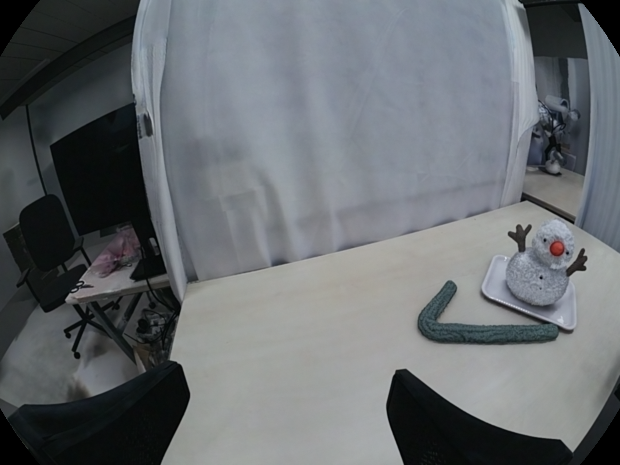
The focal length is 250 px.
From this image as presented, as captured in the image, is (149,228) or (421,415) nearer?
(421,415)

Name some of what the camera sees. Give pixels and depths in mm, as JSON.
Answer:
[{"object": "green scarf", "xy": [512, 334], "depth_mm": 316}, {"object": "plush snowman", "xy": [529, 266], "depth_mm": 356}]

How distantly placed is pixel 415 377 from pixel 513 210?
3.508 feet

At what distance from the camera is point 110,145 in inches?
20.75

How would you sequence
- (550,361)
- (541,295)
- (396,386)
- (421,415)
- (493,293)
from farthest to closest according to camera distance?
(493,293) → (541,295) → (550,361) → (396,386) → (421,415)

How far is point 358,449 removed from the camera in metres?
0.24

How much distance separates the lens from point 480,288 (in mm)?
461

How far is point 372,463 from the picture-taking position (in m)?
0.21

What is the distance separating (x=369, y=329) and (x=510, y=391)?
0.29m

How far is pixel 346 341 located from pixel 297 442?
0.20 metres

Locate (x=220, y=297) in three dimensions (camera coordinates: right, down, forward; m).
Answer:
(-0.222, 0.160, 0.565)

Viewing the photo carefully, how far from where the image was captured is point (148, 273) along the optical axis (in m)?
0.68

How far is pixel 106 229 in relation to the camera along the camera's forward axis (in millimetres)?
1092

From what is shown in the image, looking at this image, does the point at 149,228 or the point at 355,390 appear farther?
the point at 149,228

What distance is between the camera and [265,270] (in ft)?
2.13

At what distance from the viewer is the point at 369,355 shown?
38.0 centimetres

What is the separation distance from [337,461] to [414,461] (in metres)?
0.29

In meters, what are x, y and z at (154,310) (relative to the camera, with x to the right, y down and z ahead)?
(-1.210, 0.604, 1.577)
